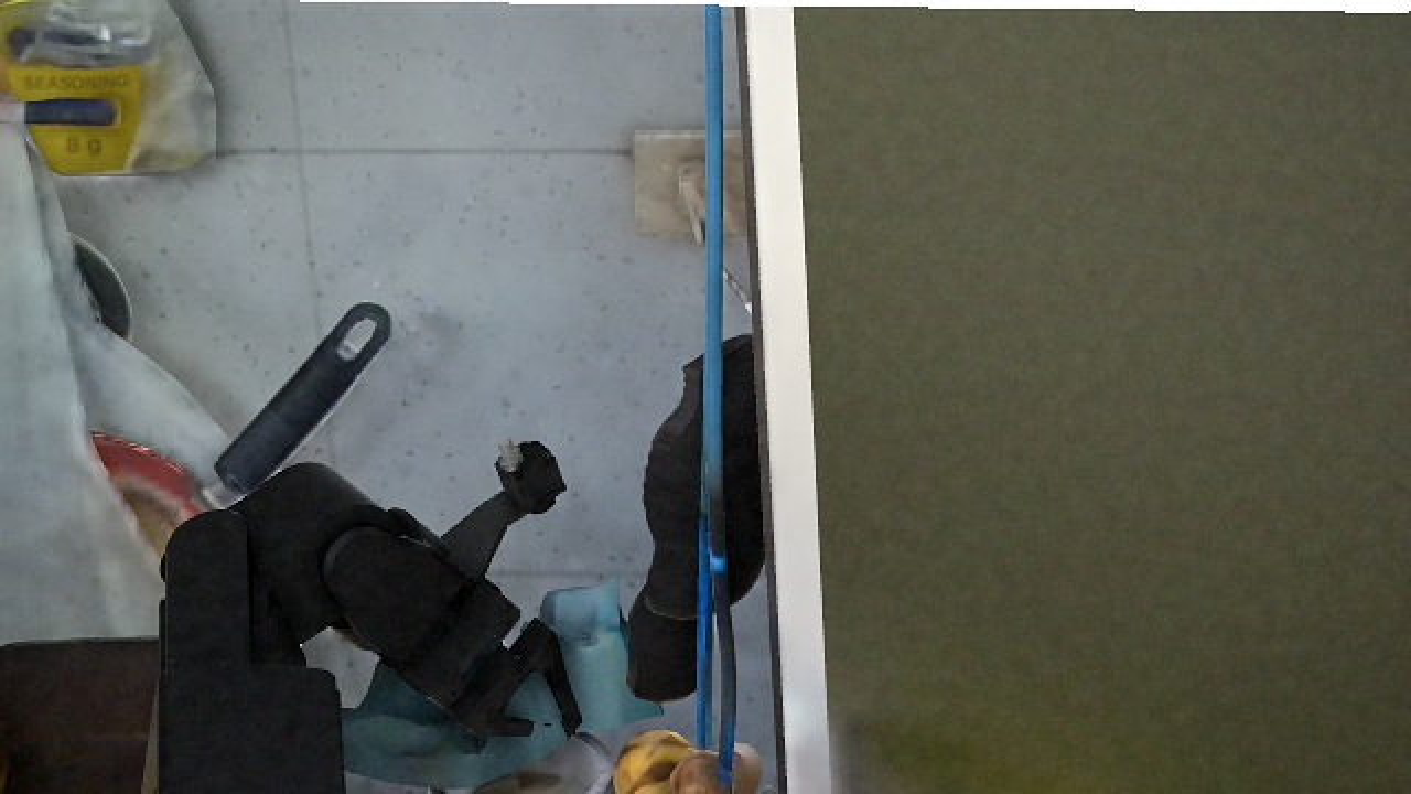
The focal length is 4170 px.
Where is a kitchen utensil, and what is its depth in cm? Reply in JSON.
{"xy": [278, 435], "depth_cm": 250.7}
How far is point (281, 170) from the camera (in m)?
2.558
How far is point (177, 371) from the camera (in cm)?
263.5
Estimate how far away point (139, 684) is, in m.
2.472
